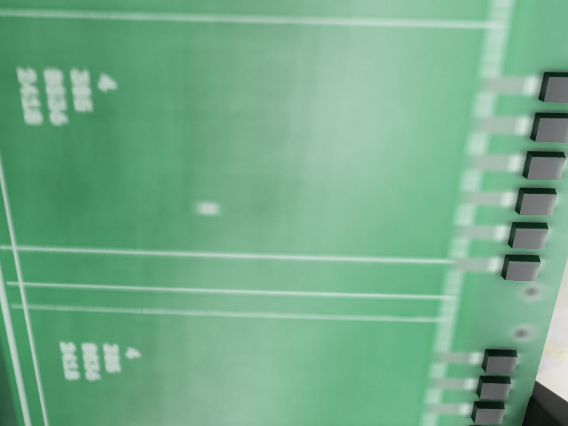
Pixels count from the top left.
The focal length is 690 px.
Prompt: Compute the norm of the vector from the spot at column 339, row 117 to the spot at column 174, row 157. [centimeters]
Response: 2.0 centimeters.

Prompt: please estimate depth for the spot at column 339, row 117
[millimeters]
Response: 79 millimeters.

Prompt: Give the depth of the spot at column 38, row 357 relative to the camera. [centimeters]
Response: 9.7 centimeters.

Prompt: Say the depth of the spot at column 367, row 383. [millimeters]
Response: 98 millimeters.

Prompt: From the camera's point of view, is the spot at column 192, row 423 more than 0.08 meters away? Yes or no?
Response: Yes.

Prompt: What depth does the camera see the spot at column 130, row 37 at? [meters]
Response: 0.075 meters.

